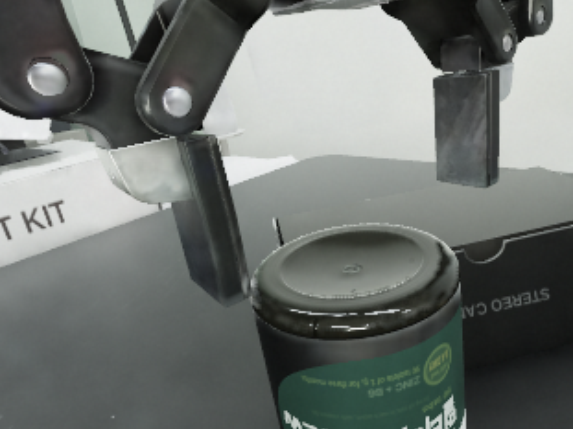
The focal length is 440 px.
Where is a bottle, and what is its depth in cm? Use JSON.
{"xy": [402, 405], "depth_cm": 11.6}
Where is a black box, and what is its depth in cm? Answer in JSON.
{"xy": [561, 273], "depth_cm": 23.8}
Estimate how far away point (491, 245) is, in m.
0.226
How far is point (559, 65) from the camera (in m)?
1.256
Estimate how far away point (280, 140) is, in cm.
195.2
